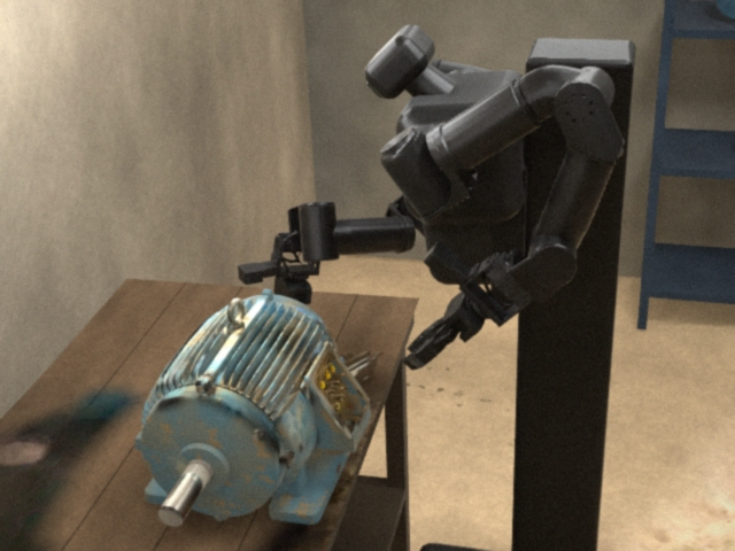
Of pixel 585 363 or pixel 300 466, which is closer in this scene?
pixel 300 466

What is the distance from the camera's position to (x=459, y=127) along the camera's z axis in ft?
5.528

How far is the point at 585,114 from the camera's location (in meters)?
1.571

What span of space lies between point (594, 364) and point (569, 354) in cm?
5.1

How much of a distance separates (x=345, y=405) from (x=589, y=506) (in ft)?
1.870

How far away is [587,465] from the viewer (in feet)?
7.028

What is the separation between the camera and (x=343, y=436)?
191.9 cm

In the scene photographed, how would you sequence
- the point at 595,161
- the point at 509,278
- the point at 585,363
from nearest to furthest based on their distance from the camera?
the point at 595,161
the point at 509,278
the point at 585,363

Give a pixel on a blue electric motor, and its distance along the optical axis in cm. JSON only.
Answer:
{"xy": [252, 425], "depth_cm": 179.4}

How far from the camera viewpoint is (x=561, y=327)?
2013 mm

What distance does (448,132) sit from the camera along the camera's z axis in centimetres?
169.7

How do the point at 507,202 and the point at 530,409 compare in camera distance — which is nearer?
the point at 507,202

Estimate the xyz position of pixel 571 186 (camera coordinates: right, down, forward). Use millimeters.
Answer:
(316, -138, 1657)

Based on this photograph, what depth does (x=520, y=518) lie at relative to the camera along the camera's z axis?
7.363 feet

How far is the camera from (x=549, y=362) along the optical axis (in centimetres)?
205.4

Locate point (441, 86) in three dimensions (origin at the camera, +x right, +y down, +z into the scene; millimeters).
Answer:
(132, -337, 1906)

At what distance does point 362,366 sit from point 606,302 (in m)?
0.589

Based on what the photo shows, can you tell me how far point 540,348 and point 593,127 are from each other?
591 millimetres
